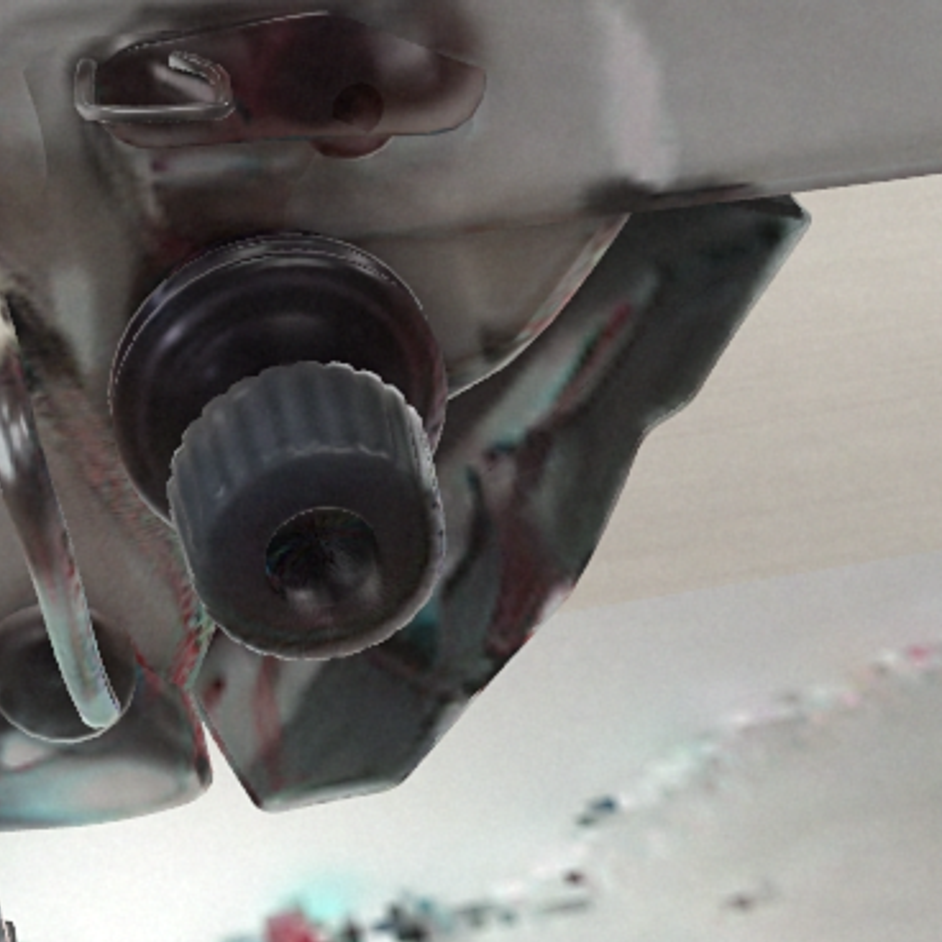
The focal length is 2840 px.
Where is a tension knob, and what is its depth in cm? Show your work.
Position in the image: (321, 508)
Opposite edges: (277, 366), (335, 655)
Size in the image = √((335 - 277)² + (655 - 366)²) = 295 px
Real size ≈ 2.0 cm
Depth = focal length · real size / size in the image = 2840 · 2.0 / 295 = 19.3 cm
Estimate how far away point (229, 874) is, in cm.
35.1
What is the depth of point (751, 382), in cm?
43.9
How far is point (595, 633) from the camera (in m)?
0.388
